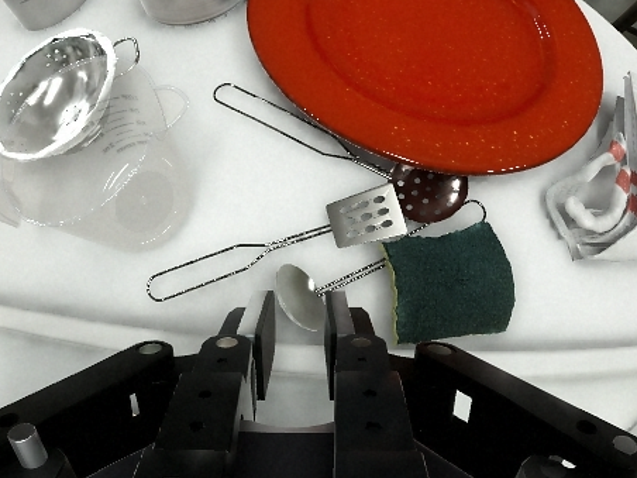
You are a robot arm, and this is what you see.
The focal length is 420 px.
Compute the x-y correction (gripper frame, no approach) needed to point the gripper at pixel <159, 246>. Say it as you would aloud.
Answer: left eight centimetres, then up zero centimetres
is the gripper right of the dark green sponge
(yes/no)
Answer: no
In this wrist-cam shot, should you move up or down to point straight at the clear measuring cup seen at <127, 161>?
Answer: up
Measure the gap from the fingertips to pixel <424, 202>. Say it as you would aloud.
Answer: twelve centimetres
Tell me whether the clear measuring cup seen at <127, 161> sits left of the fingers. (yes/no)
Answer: yes
